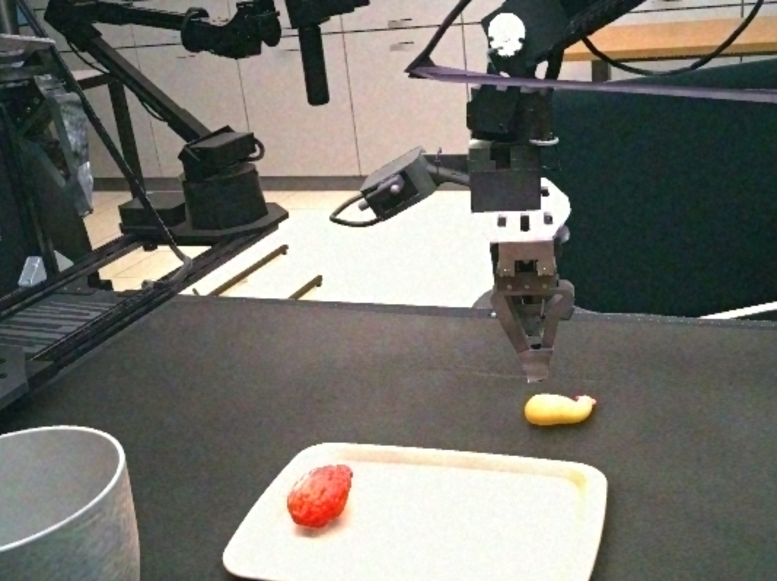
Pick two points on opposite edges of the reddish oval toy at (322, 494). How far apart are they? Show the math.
Real span ≈ 3.4 cm
Edge pixels: (306, 473), (338, 515)
Span in pixels = sqrt((338 - 306)^2 + (515 - 473)^2) = 53 px
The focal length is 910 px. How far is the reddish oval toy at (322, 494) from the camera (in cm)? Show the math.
Depth = focal length * real span / span in pixels = 910 * 3.4 / 53 = 58.4 cm
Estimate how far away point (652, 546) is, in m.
0.55
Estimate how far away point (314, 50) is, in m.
1.10
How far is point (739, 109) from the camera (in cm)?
129.5
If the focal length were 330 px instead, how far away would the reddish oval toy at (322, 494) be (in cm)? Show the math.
Depth = focal length * real span / span in pixels = 330 * 3.4 / 53 = 21.2 cm
